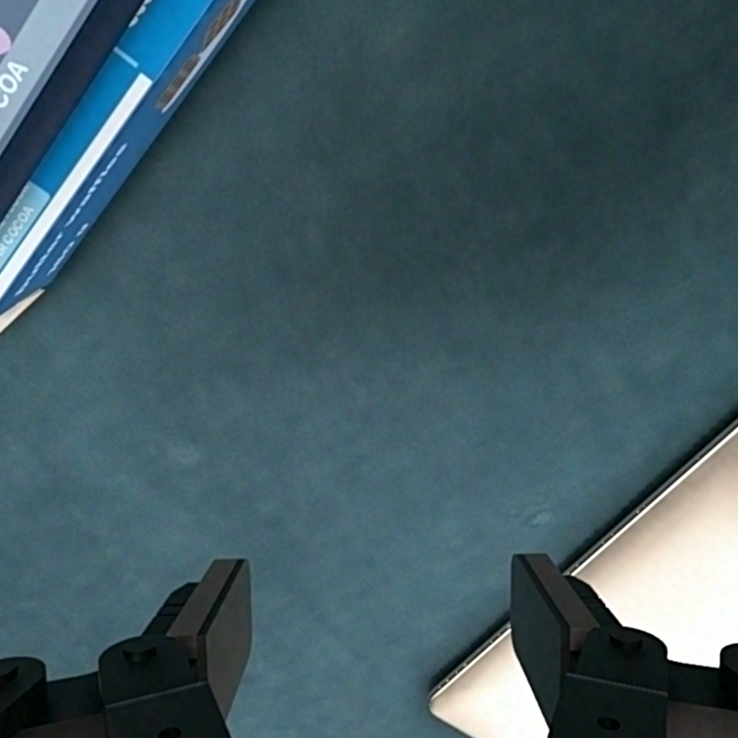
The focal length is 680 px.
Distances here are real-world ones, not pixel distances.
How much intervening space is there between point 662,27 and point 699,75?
25 mm

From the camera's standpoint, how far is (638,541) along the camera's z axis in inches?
12.85

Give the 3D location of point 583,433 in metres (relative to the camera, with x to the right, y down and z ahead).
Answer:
(0.102, 0.031, 0.320)

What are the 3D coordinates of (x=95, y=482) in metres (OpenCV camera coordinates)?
(-0.125, 0.052, 0.313)

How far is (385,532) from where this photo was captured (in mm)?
333

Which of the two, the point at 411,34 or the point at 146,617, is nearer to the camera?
the point at 411,34

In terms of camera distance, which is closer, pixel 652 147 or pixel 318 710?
pixel 652 147

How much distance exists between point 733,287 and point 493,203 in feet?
0.381

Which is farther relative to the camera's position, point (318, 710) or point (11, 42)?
point (318, 710)

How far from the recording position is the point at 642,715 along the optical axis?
7.6 centimetres

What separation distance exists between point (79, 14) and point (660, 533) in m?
0.310

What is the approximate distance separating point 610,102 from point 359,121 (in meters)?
0.099

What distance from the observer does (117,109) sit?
203 mm

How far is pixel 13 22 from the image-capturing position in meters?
0.164

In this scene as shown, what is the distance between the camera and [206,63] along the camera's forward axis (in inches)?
9.82

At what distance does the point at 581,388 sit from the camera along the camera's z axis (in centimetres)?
31.1

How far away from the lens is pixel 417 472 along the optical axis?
322 mm
